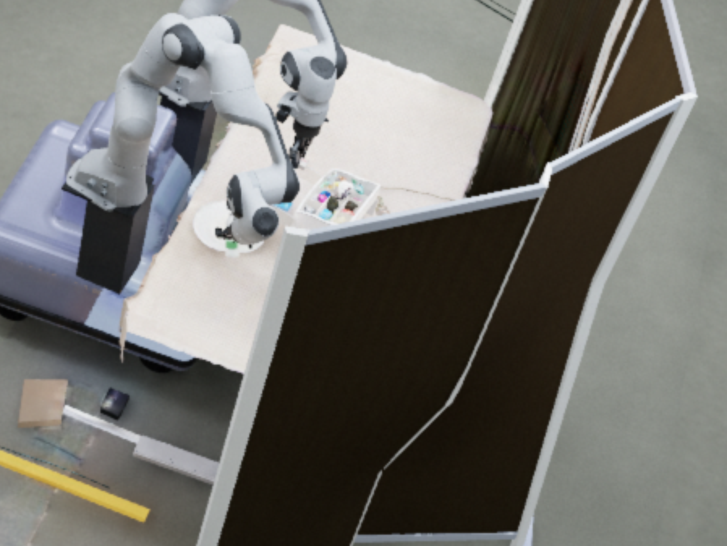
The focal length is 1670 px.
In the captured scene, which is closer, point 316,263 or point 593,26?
point 316,263

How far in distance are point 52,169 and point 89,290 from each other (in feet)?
1.515

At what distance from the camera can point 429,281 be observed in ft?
11.668

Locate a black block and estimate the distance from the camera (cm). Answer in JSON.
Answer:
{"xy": [117, 405], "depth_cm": 499.8}

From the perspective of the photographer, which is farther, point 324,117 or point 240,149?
point 240,149

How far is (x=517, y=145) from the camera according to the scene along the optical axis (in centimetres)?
551.4

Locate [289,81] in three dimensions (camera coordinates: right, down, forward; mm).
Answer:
(-195, -500, 4351)

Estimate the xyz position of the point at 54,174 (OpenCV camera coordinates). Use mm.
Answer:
(-946, -302, 5091)

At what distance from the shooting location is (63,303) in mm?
4942

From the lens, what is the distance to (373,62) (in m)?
5.228

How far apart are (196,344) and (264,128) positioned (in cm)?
59.8

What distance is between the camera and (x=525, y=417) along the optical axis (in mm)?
4535

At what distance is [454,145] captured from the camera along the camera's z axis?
5.055 meters

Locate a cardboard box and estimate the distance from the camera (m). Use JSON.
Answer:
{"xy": [36, 412], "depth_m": 4.911}

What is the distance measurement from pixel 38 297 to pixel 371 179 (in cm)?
105.5

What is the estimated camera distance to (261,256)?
14.982ft

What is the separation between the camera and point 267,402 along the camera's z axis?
11.933 ft

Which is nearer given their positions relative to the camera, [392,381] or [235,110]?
[392,381]

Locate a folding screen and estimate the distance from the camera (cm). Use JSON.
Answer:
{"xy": [384, 336], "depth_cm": 364.2}

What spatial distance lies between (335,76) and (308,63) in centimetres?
8.0
